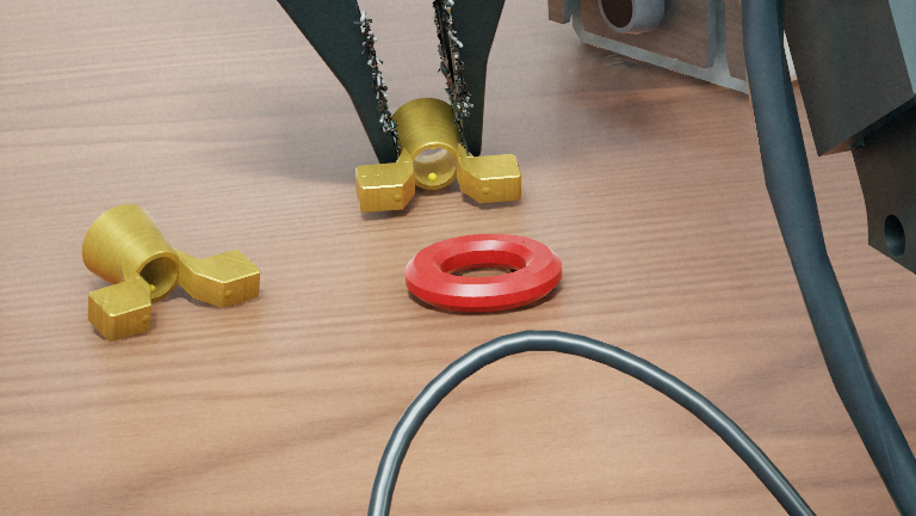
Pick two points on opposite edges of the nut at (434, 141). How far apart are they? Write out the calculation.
Physical size: about 2.5 cm
Edges: (431, 98), (439, 189)
Size in pixels = sqrt((439 - 431)^2 + (189 - 98)^2) = 91 px
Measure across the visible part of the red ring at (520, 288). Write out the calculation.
Physical size: about 3.8 cm
Edges: (404, 272), (562, 272)
Size in pixels = 562 - 404 = 158 px
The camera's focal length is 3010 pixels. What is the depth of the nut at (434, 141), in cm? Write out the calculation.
Distance = focal length * physical size / size in pixels = 3010 * 2.5 / 91 = 82.7 cm
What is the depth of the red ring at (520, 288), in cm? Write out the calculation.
Distance = focal length * physical size / size in pixels = 3010 * 3.8 / 158 = 72.4 cm
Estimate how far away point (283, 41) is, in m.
0.93
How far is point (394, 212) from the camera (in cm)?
78.2
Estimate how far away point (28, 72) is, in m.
0.91
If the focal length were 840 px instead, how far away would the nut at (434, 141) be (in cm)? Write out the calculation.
Distance = focal length * physical size / size in pixels = 840 * 2.5 / 91 = 23.1 cm
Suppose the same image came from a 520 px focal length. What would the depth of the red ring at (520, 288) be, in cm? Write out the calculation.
Distance = focal length * physical size / size in pixels = 520 * 3.8 / 158 = 12.5 cm
